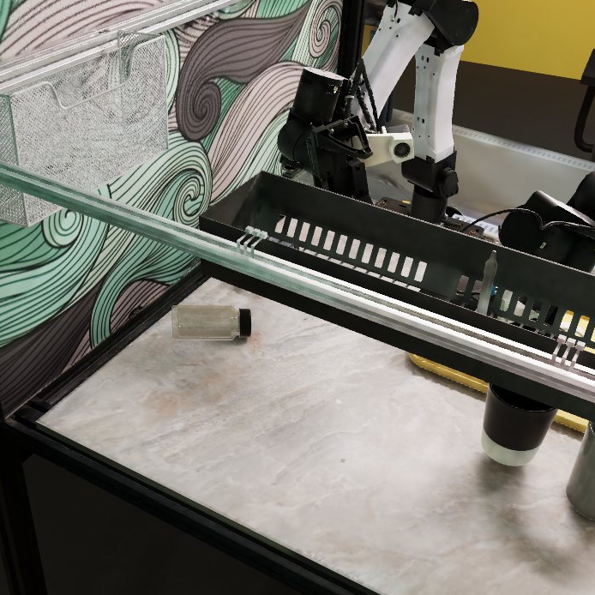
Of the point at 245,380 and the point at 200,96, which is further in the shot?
the point at 200,96

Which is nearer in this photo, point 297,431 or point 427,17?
point 297,431

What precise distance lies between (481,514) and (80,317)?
2.053ft

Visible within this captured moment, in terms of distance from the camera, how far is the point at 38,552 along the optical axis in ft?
4.089

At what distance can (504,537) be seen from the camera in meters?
0.963

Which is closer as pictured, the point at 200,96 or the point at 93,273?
the point at 93,273

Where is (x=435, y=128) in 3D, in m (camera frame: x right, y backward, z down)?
(0.219, -1.364, -0.269)

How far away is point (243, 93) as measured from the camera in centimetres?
144.7

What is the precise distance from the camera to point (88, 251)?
1.195 meters

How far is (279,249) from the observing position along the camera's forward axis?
2.381 ft

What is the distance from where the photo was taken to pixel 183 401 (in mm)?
1117

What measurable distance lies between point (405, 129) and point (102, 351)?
0.527 meters

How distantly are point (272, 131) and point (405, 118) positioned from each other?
0.468m

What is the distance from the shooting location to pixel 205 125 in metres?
1.374

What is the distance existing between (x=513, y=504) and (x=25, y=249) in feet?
2.246

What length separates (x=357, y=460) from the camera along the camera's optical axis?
104.9cm

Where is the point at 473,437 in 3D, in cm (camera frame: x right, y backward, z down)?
(23.0, -109.7, 18.3)
